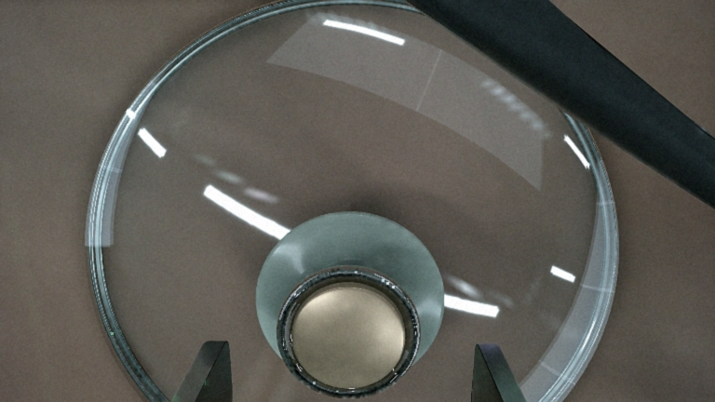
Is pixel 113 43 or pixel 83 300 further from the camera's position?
pixel 83 300

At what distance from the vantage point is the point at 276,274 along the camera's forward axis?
0.184m

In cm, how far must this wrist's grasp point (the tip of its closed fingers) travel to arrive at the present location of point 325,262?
3.5

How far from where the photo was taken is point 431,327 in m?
0.189

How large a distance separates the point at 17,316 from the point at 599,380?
268mm

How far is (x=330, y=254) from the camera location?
18.0 centimetres

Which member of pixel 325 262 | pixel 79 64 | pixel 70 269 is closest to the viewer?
pixel 325 262

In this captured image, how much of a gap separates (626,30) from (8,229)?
0.882ft

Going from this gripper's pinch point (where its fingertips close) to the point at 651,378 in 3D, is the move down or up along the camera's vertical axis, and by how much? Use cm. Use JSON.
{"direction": "down", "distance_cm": 3.5}

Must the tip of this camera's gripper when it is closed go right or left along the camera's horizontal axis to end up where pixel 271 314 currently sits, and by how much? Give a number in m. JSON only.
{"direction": "left", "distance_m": 0.029}

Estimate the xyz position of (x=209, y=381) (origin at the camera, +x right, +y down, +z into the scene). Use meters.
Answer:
(-0.038, 0.046, 0.130)

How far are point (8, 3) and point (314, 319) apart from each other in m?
0.171

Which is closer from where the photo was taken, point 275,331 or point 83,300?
point 275,331

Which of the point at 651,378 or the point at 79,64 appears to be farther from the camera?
the point at 651,378

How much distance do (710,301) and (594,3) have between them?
141 mm

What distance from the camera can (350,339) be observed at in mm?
161

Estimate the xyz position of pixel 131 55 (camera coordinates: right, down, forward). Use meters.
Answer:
(-0.090, -0.058, 0.201)

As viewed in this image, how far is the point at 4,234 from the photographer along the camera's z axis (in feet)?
0.719

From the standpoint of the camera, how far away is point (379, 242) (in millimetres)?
180

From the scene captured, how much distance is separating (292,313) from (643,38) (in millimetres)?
171

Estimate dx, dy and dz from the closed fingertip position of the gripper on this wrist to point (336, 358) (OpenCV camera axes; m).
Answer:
(-0.003, 0.004, 0.006)

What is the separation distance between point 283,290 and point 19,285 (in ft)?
0.427

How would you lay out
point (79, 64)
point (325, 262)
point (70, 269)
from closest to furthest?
point (325, 262)
point (79, 64)
point (70, 269)

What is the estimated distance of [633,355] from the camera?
23.1 cm

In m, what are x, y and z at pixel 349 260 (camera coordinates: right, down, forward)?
(-0.003, 0.021, 0.179)

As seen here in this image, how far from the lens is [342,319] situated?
0.525ft

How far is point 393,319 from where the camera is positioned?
0.527 feet
